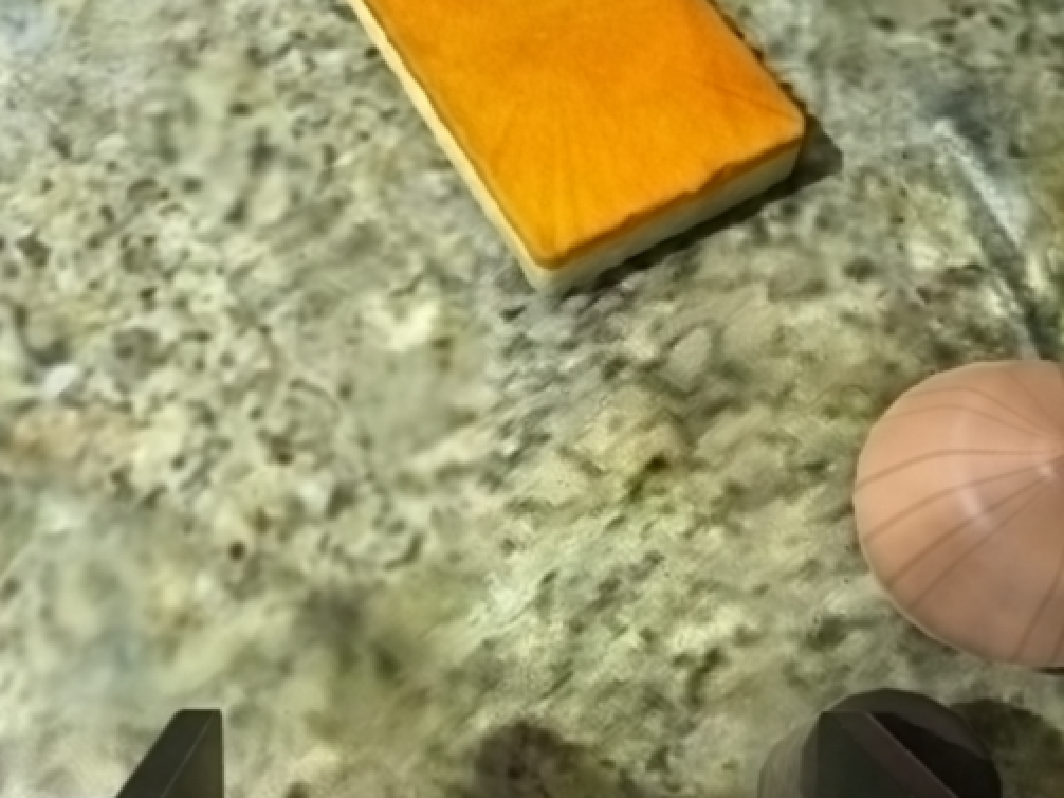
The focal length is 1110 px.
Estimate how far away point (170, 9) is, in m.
0.298
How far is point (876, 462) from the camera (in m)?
0.204
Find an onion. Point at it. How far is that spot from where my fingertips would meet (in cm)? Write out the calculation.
Where the fingertips would meet: pixel (518, 743), depth ~ 17.7 cm
Onion: pixel (1022, 534), depth ~ 18.1 cm
Ahead = object depth - fingertip depth = 18.1 - 17.7 = 0.4 cm
Right of the fingertips ~ 8.2 cm
Down from the fingertips ~ -3.3 cm
Distance = sqrt(ahead**2 + right**2 + down**2) = sqrt(0.4**2 + 8.2**2 + (-3.3)**2) = 8.8 cm
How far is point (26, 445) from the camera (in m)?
0.252
